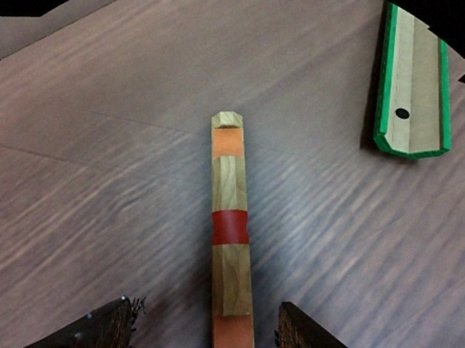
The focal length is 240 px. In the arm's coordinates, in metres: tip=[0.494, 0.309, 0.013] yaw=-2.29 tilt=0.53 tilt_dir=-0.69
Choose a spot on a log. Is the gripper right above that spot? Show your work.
Log: pixel (230, 202)
Going straight down, the gripper lands at: (215, 302)
Gap right in the image ≈ 0.007 m
Gap up in the image ≈ 0.050 m
Image right, in the arm's axes = (cos(yaw), sin(yaw)) = (cos(-2.29), sin(-2.29)) = (-0.659, -0.752)
Image up, in the arm's axes = (-sin(yaw), cos(yaw)) = (0.752, -0.659)
Move = gap right × image right + gap up × image up = 0.007 × (-0.659, -0.752) + 0.050 × (0.752, -0.659) = (0.033, -0.038) m
Target = tip + move = (0.494, 0.309) + (0.033, -0.038) = (0.527, 0.271) m
Distance to move = √(0.033² + (-0.038)²) = 0.050 m
Lined up (within 0.02 m)? 0.050 ≥ 0.02, so no
